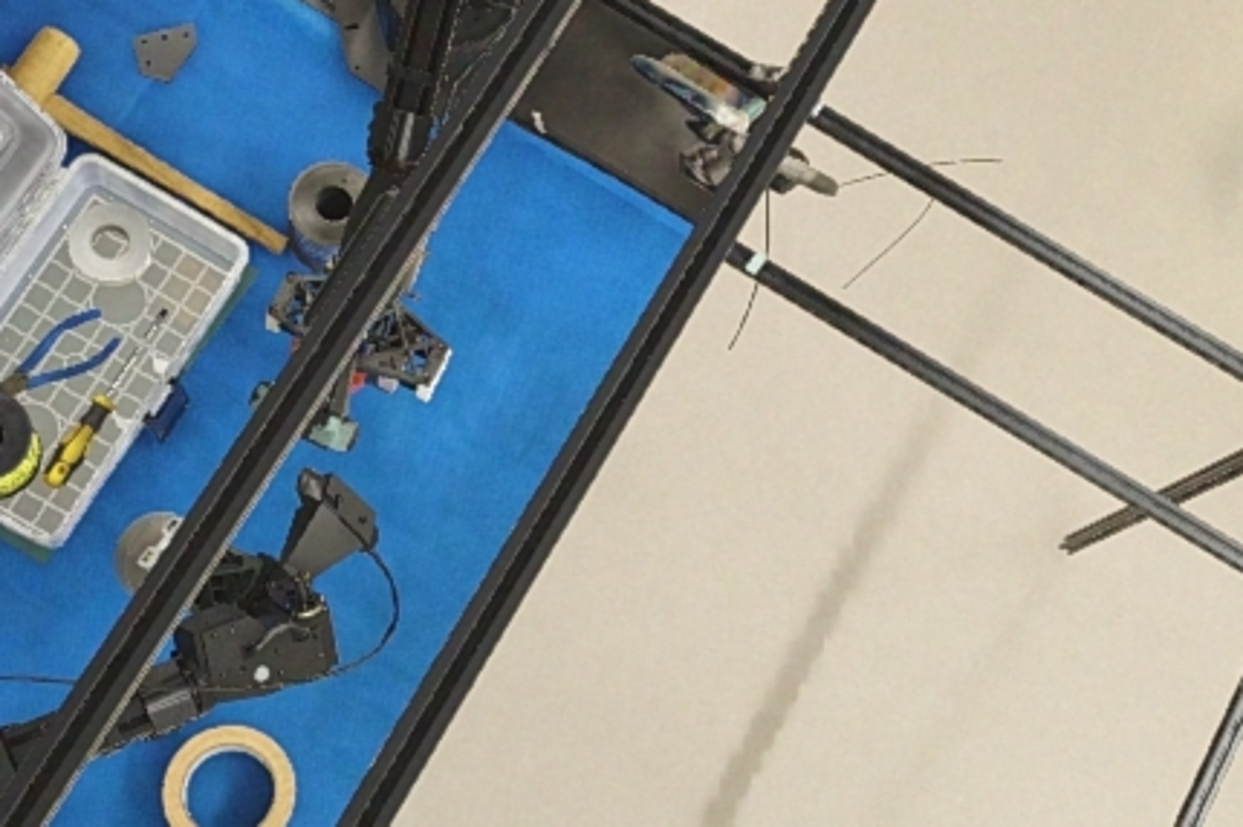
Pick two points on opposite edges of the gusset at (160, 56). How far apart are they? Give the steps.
Actual size ≈ 5.0 cm
Opposite edges: (139, 61), (193, 50)
Size in the image = √((193 - 139)² + (61 - 50)²) = 55 px
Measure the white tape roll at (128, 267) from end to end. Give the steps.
Actual size ≈ 7.6 cm
Opposite edges: (81, 274), (141, 214)
Size in the image = √((141 - 81)² + (274 - 214)²) = 85 px
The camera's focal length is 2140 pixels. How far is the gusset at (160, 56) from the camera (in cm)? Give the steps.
Depth = focal length × actual size / size in the image = 2140 × 5.0 / 55 = 194.5 cm
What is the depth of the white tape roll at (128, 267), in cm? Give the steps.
Depth = focal length × actual size / size in the image = 2140 × 7.6 / 85 = 191.3 cm
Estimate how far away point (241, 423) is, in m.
1.94
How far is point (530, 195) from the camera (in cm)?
204.7
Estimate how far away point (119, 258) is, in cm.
193.1
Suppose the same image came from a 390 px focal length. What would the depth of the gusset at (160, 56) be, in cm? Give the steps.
Depth = focal length × actual size / size in the image = 390 × 5.0 / 55 = 35.5 cm
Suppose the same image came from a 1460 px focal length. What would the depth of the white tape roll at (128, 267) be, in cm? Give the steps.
Depth = focal length × actual size / size in the image = 1460 × 7.6 / 85 = 130.5 cm
